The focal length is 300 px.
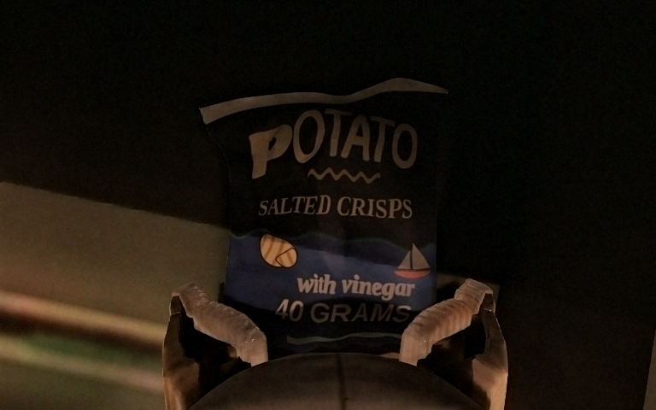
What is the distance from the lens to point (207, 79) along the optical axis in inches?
8.64

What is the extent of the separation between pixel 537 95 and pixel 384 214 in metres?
0.155

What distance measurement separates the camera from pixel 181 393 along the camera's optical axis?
0.286 ft

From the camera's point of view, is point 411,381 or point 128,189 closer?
point 411,381

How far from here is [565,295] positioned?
0.157 meters

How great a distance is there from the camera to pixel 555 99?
196mm

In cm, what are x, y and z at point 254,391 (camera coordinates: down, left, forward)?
(4.0, 1.6, 6.4)

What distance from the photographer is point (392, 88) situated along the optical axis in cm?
17.9

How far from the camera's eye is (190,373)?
9.1 cm

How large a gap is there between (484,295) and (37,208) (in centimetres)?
29.8

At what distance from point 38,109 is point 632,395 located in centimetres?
37.3

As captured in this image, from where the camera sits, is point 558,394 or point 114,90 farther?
point 114,90

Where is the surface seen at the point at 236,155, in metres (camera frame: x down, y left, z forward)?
(-0.030, 0.056, 0.184)

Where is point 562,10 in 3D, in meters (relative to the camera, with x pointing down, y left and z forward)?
(-0.135, -0.163, 0.208)

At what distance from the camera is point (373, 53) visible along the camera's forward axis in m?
0.220

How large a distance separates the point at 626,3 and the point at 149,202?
0.309 m

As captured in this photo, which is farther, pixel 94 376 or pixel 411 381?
pixel 94 376

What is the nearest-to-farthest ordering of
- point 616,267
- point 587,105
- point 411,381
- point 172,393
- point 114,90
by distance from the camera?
point 411,381
point 172,393
point 616,267
point 587,105
point 114,90

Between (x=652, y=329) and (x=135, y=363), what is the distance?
11.17 inches

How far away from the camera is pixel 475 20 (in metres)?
0.221

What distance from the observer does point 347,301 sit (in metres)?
0.168

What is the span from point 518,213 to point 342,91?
0.152 metres

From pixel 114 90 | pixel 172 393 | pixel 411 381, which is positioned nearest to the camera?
pixel 411 381
